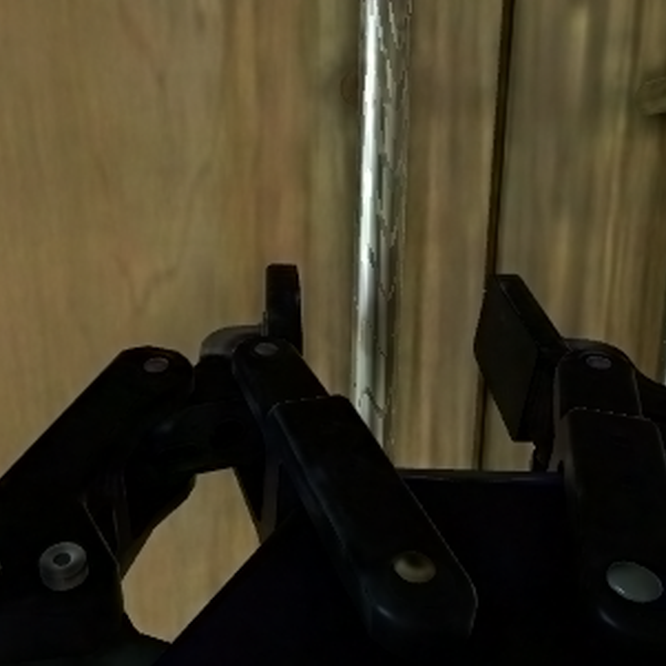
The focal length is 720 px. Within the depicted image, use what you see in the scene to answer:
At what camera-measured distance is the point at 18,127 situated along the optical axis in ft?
0.612

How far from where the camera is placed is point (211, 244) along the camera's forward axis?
202 millimetres

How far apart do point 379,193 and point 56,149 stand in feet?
0.288

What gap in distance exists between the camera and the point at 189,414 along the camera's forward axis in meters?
0.117

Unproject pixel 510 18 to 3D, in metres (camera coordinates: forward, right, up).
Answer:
(0.213, 0.048, 0.087)

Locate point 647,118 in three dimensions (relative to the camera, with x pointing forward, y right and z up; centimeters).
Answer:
(22.5, 9.0, 6.1)

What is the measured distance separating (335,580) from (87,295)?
0.456 feet

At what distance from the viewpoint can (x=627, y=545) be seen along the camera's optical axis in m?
0.084

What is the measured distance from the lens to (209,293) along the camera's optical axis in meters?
0.203

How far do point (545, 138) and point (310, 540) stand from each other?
0.545 feet

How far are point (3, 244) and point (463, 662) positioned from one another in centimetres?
16.6

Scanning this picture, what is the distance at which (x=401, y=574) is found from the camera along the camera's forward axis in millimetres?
76

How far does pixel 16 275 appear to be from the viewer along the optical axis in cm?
19.2

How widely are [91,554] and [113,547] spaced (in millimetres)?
26

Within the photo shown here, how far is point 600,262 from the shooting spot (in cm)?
22.9

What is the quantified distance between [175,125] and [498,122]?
0.308 ft

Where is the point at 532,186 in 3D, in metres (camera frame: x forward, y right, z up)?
(0.221, 0.057, 0.042)

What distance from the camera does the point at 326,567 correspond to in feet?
0.278
